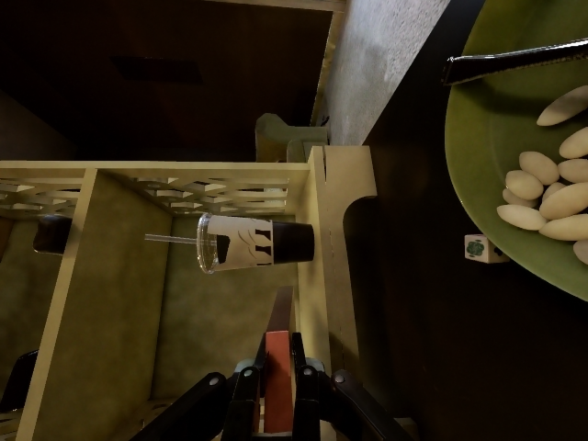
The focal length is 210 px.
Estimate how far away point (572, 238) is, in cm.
9.6
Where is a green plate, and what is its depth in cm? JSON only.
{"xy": [509, 100], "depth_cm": 12.6}
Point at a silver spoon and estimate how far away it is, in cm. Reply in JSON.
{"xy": [535, 56], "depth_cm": 9.3}
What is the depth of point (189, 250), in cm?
49.0
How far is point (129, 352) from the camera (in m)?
0.348
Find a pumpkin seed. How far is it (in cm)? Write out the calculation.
Position in the image: (544, 171)
Opposite edges: (521, 153), (558, 179)
Size in the image = √((558 - 521)² + (179 - 153)²) = 45 px
True size ≈ 2.2 cm
Distance = focal length × true size / size in the image = 210 × 2.2 / 45 = 10.3 cm
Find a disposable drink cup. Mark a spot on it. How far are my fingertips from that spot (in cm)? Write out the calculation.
Where the fingertips would meet: at (282, 343), depth ≈ 16.7 cm
Disposable drink cup: at (240, 246), depth ≈ 28.0 cm
Ahead = object depth - fingertip depth = 28.0 - 16.7 = 11.3 cm
Right of the fingertips ≈ -6.3 cm
Down from the fingertips ≈ -6.3 cm
Distance = √(ahead² + right² + down²) = √(11.3² + (-6.3)² + (-6.3)²) = 14.4 cm
